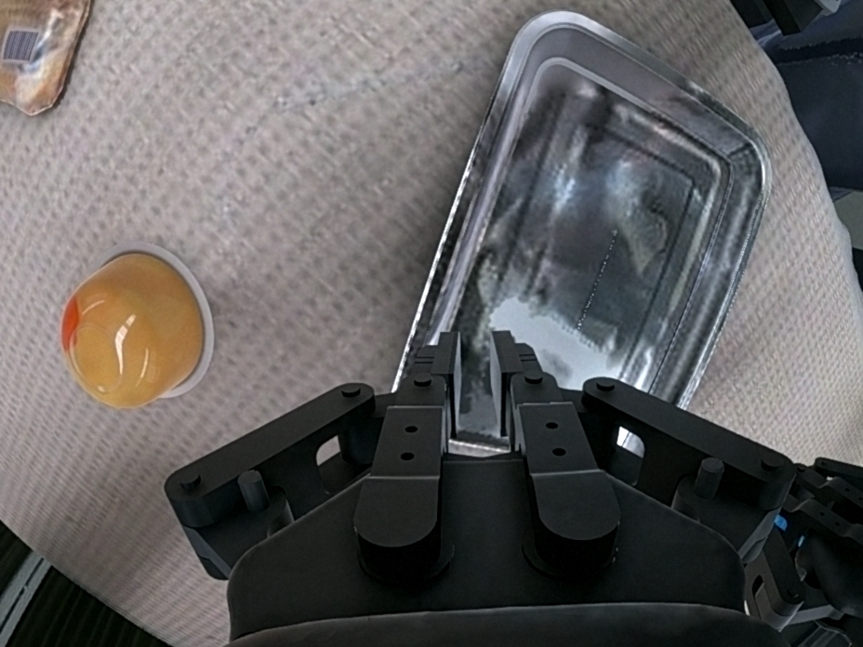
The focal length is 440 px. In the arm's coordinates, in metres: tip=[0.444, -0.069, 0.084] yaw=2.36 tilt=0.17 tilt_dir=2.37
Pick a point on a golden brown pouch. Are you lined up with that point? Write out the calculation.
Golden brown pouch: at (35, 81)
Going straight down, the gripper lands at: (450, 309)
Offset right in the image ≈ -0.225 m
Offset up in the image ≈ 0.143 m
Image right, in the arm's axes = (cos(yaw), sin(yaw)) = (cos(2.36), sin(2.36)) = (-0.710, 0.704)
Image up, in the arm's axes = (-sin(yaw), cos(yaw)) = (-0.704, -0.710)
Move = offset right × image right + offset up × image up = -0.225 × (-0.710, 0.704) + 0.143 × (-0.704, -0.710) = (0.059, -0.260) m
New position = tip + move = (0.444, -0.069) + (0.059, -0.260) = (0.503, -0.329) m
Distance to move = √(0.059² + (-0.260)²) = 0.267 m
Lined up (within 0.02 m)? 0.267 ≥ 0.02, so no
